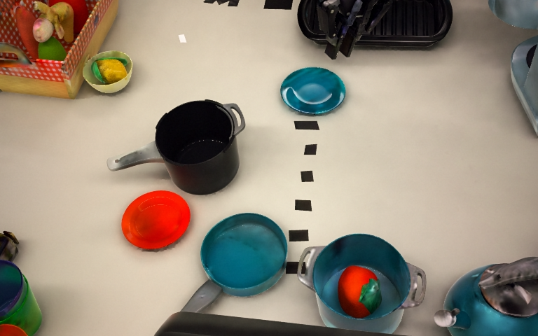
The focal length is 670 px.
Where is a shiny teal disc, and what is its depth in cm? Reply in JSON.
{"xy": [326, 93], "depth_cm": 106.0}
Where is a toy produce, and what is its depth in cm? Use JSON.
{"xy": [353, 288], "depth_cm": 79.2}
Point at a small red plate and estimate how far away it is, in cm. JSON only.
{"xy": [168, 223], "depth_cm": 93.6}
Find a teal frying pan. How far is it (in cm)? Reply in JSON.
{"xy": [252, 261], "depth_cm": 88.9}
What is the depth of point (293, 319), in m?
0.835
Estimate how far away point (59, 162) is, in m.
1.027
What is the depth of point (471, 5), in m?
1.163
